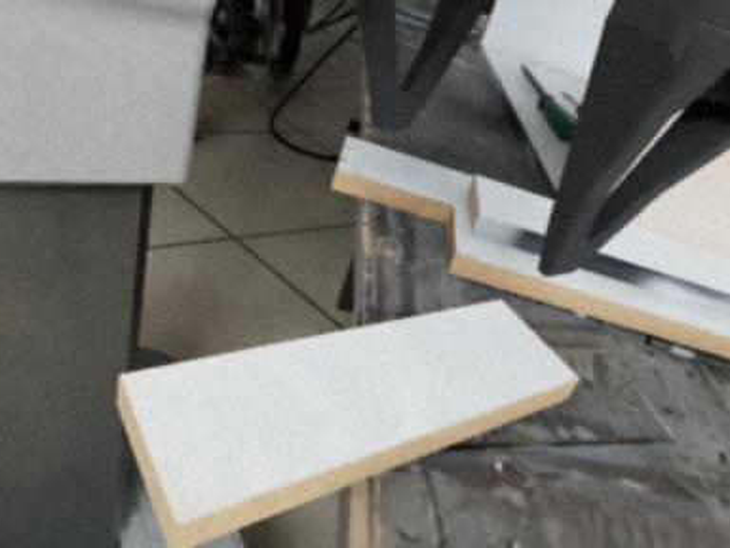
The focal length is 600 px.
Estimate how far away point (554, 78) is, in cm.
82.4
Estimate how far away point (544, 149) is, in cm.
56.6
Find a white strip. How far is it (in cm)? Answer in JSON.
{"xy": [390, 185], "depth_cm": 39.4}
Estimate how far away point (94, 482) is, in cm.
58.6
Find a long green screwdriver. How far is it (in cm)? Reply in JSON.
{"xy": [554, 115], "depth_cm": 61.4}
